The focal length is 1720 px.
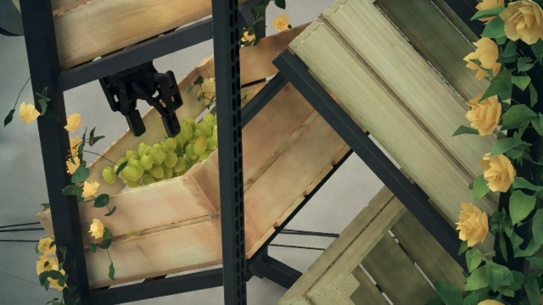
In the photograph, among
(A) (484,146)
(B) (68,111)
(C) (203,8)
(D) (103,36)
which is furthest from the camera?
(B) (68,111)

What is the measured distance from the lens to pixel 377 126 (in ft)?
6.466

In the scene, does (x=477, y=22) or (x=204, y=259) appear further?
(x=204, y=259)

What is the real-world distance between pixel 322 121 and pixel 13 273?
89.0cm

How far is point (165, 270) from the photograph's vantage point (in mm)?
2409

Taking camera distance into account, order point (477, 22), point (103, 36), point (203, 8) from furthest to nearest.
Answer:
point (103, 36)
point (203, 8)
point (477, 22)

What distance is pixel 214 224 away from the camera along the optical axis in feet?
7.471

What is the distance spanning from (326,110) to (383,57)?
0.115 m

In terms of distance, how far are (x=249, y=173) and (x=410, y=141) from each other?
40.0cm

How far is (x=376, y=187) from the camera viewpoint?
323.6cm

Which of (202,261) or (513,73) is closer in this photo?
(513,73)

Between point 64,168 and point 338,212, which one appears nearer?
point 64,168

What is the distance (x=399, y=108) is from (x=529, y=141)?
19.4 cm

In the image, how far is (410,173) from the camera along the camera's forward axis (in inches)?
78.16

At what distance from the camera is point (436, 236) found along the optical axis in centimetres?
199.4

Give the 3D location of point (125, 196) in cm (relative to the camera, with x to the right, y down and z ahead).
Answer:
(-20.0, 6.1, 235.6)

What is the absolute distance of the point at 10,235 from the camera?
10.311 ft

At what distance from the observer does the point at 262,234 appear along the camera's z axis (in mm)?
2302

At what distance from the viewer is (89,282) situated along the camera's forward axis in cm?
254.0

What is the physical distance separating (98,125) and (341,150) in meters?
1.039

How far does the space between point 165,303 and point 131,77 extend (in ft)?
1.983

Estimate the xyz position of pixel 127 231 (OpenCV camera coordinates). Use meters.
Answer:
(-0.202, 0.111, 2.404)

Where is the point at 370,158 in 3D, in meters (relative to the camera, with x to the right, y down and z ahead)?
(0.114, 0.006, 1.982)
